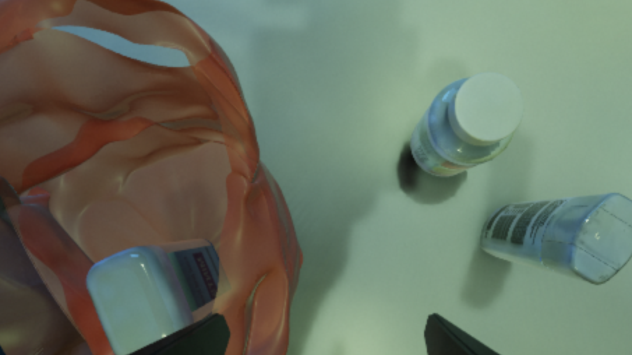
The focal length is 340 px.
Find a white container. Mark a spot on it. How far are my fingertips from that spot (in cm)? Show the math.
Where the fingertips would meet: pixel (326, 323), depth ≈ 10.8 cm
White container: pixel (529, 222), depth ≈ 21.0 cm
Ahead = object depth - fingertip depth = 21.0 - 10.8 = 10.2 cm
Right of the fingertips ≈ 12.0 cm
Down from the fingertips ≈ -2.8 cm
Total distance = √(ahead² + right² + down²) = √(10.2² + 12.0² + (-2.8)²) = 16.0 cm
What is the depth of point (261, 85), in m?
0.286
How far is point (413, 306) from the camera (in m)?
0.280
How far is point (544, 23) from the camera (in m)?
0.287
